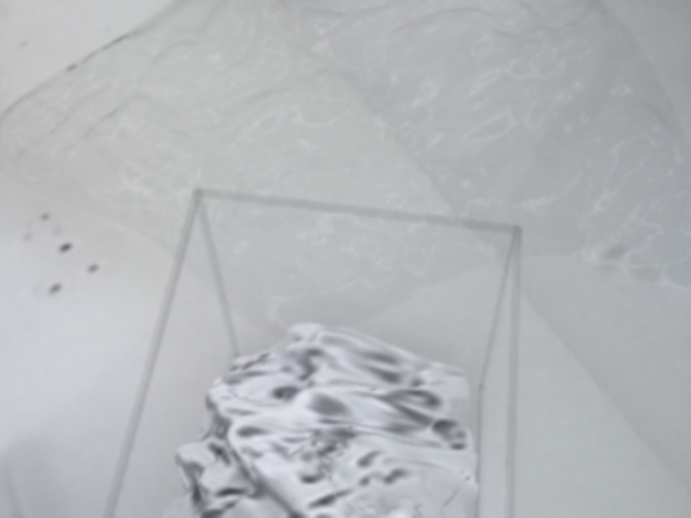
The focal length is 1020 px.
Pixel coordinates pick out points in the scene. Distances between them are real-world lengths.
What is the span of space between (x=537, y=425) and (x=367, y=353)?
0.04 meters

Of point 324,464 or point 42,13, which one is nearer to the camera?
point 324,464

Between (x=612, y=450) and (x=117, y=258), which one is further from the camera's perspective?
(x=117, y=258)

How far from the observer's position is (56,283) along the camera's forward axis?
230 millimetres

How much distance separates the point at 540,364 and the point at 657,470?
3.2 cm

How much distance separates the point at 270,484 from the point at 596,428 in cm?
8.3

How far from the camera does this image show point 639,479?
0.675 ft

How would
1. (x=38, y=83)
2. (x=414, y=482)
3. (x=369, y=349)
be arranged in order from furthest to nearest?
(x=38, y=83) → (x=369, y=349) → (x=414, y=482)

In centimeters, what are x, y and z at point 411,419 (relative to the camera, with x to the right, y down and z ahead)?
(1.2, 3.0, 19.0)

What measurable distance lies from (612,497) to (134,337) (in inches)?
4.14

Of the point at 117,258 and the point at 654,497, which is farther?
the point at 117,258

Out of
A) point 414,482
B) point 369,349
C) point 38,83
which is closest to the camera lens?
point 414,482

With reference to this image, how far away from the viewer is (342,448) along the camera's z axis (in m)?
0.16

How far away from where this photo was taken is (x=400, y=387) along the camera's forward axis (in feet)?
0.66

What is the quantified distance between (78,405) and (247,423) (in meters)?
0.06

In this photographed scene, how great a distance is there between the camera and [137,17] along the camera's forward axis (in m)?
0.28

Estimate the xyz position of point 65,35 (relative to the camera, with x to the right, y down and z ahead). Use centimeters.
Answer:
(-7.7, -6.2, 27.9)

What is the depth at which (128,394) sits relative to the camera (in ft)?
0.70

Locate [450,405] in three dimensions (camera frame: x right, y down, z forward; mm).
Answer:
(20, 28, 196)

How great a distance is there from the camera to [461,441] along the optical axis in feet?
0.61

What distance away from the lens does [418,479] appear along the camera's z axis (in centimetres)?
16.0

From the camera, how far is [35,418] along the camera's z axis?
0.688 feet
